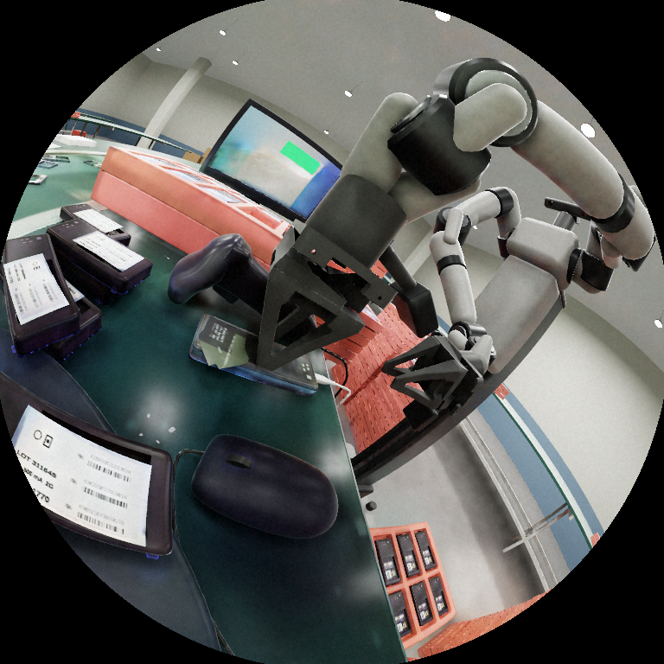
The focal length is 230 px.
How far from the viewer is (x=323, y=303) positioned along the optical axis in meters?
0.131

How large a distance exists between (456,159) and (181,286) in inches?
8.44

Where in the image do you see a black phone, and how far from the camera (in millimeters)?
(119, 478), 48 millimeters

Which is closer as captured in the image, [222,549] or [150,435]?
[222,549]

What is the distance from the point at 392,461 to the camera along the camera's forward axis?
670 mm

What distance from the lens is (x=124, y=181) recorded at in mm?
174

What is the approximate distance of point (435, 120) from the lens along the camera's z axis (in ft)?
0.248

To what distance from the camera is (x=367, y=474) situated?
2.325 ft

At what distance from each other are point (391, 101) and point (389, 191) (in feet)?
0.200

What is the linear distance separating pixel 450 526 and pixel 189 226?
2.036 m

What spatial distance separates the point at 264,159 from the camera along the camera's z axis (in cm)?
58.3

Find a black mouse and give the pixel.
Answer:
[259,495]

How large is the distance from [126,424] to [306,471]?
0.324 feet

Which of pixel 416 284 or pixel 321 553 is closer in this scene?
pixel 321 553

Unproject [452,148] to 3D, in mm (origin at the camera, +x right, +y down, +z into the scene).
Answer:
(64, -98, 85)

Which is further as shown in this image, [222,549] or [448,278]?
[448,278]

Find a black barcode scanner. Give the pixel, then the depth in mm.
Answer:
[228,259], 175 mm

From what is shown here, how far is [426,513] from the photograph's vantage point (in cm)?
112.9

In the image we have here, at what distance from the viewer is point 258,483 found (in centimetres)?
8.6

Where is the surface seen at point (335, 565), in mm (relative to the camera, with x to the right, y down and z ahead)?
(2, 132, 85)
